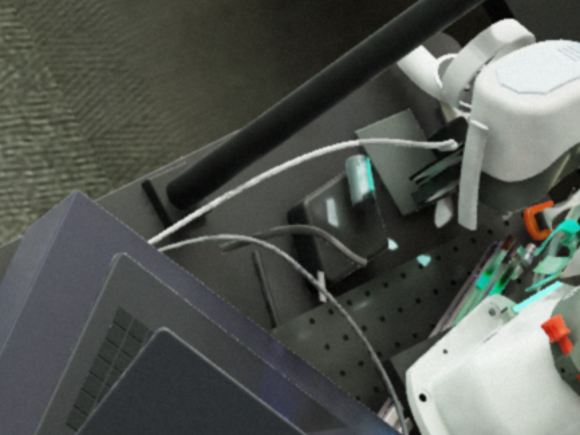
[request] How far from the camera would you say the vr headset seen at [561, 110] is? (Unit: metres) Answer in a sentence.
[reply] The camera depth at the vr headset seen at [561, 110] is 3.30 m.
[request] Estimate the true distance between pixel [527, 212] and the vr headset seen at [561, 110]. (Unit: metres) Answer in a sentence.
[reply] The 3D distance between pixel [527, 212] and the vr headset seen at [561, 110] comes to 0.24 m.
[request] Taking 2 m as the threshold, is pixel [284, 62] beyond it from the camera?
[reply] Yes
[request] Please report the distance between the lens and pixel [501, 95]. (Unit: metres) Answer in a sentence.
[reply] Looking through the camera, pixel [501, 95] is about 3.30 m away.
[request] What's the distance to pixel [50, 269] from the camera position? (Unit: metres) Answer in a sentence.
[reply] The camera depth at pixel [50, 269] is 3.09 m.
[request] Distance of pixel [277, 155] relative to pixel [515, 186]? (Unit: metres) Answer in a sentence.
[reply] The estimated distance from pixel [277, 155] to pixel [515, 186] is 0.23 m.
